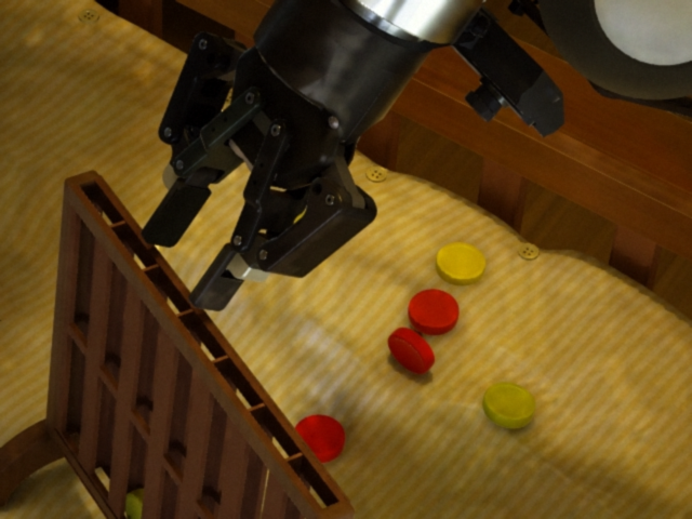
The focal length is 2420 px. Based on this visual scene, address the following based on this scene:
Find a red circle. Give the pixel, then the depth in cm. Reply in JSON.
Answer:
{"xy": [403, 343], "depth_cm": 147.7}

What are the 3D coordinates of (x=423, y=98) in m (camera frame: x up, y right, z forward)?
(0.105, 0.050, 1.579)

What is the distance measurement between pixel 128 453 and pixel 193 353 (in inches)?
5.63

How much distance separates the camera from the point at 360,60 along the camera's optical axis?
1124 mm

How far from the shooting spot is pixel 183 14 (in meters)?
2.927

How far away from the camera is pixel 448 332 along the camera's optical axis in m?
1.513

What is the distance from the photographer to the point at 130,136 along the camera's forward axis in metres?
1.604

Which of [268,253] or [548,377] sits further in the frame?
[548,377]

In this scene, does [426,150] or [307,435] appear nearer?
[307,435]

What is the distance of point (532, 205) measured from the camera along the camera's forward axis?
2742 millimetres

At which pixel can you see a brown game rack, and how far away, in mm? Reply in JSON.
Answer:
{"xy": [118, 415], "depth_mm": 1300}

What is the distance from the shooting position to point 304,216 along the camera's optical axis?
1143 millimetres

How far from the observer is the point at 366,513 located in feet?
4.719

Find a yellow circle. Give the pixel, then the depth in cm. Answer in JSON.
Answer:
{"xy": [507, 408], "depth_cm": 145.6}

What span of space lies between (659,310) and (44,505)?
15.97 inches

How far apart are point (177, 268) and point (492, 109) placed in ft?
1.303

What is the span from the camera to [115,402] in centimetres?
133.4

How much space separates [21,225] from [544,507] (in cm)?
38.9

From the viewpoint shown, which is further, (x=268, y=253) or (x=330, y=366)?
(x=330, y=366)

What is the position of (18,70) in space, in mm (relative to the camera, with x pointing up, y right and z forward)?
(127, -221, 1637)
